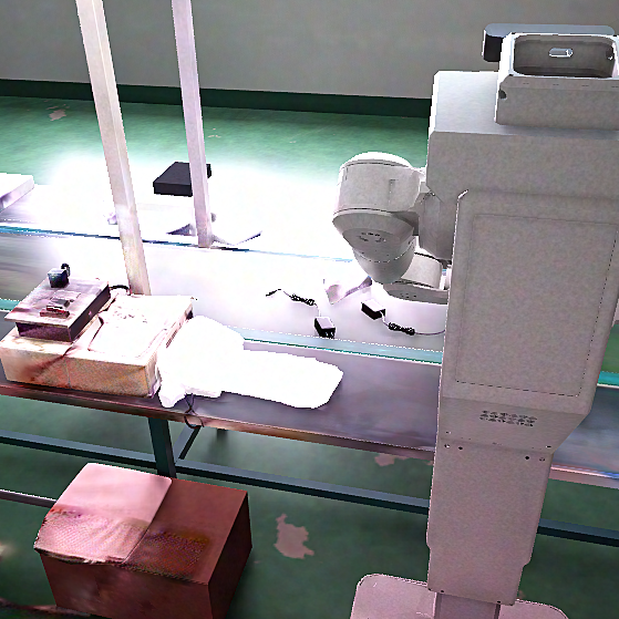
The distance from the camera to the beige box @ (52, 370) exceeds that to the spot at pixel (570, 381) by 0.73 m.
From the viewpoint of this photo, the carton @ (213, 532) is 1.92 m away.
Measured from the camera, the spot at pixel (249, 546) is 2.13 m away.
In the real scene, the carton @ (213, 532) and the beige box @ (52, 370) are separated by 0.64 m, point to point.
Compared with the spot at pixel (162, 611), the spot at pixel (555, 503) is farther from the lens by 0.42 m.
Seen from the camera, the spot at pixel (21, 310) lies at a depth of 1.64 m.
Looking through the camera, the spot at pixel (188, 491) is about 2.04 m away.
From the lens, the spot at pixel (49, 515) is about 1.96 m away.
